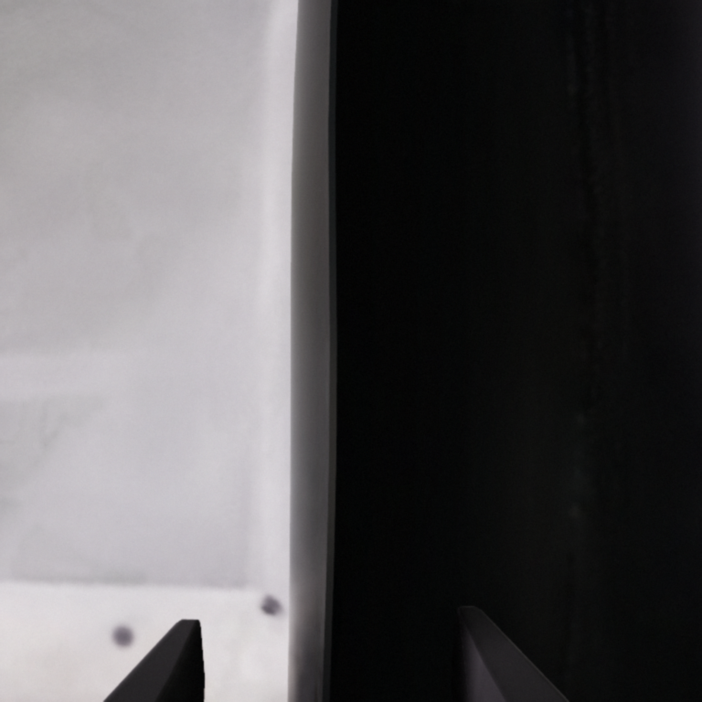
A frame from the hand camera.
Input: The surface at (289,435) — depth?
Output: Around 18.9 cm
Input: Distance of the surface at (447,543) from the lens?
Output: Around 15.9 cm
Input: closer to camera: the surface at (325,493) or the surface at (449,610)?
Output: The surface at (325,493)
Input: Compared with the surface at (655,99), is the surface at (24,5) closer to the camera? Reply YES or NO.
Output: NO
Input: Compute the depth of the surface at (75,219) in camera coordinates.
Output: Around 21.3 cm
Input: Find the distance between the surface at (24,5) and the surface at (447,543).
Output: Around 20.6 cm
